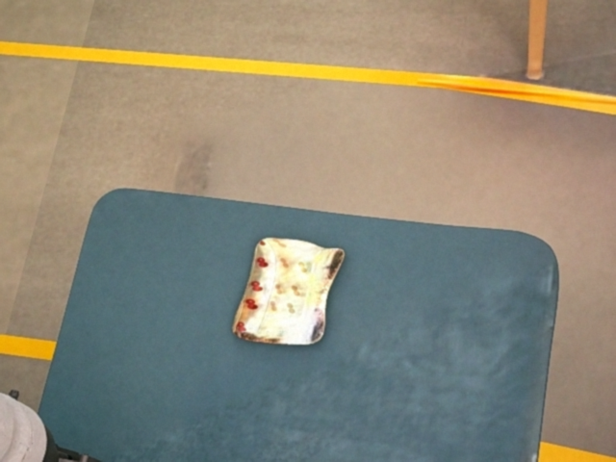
Q1. What's the 3D distance the spot at 305,185 to the spot at 150,63 in meters?
A1. 0.53

Q2. Can you measure the spot at 66,14 to the spot at 553,215 in meters?
A2. 1.34

Q3. Find the depth of the spot at 223,189. (in meters)
A3. 2.40

Q4. How far is the spot at 135,378 from where the picture was taken in meters?
A4. 1.48

Q5. camera to the spot at 150,63 distance pls
(in meters)
A5. 2.55

Q6. Please report the distance between the lens and the spot at 305,185. (in meters)
A6. 2.38

Q7. Depth to the spot at 66,14, please. (in meters)
A7. 2.64

Q8. Work out how far the spot at 253,107 is from the camera's viewpoint. (in meters)
A8. 2.47

